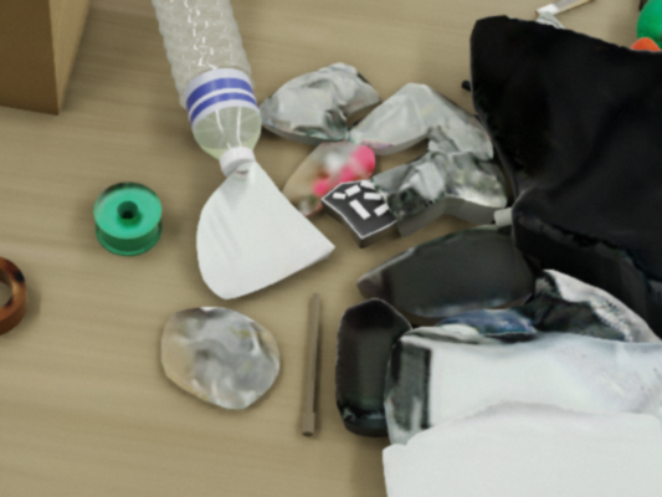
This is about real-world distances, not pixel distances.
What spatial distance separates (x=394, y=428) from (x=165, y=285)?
210mm

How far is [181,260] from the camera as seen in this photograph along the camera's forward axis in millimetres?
1402

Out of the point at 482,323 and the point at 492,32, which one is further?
the point at 492,32

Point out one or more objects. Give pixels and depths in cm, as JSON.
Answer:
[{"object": "silver wrapper", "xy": [453, 174], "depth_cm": 141.0}, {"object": "clear plastic bottle", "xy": [220, 104], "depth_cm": 141.0}]

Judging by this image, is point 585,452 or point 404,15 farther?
point 404,15

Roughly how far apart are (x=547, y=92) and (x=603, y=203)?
107 millimetres

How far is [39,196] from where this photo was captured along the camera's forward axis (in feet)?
4.674

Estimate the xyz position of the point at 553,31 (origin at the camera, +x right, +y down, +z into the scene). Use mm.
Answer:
(167, -163, 1446)

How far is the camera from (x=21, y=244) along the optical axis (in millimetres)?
1402

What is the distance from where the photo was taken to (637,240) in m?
1.314

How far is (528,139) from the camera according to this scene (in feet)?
4.627

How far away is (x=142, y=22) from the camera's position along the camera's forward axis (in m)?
1.519

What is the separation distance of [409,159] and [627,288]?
0.722ft

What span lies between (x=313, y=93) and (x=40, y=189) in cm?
21.9

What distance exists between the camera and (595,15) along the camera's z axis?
1.549 meters

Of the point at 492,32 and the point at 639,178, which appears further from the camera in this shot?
the point at 492,32

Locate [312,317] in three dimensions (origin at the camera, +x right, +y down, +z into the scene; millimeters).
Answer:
(-13, 49, 1375)

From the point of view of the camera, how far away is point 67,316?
1.371m
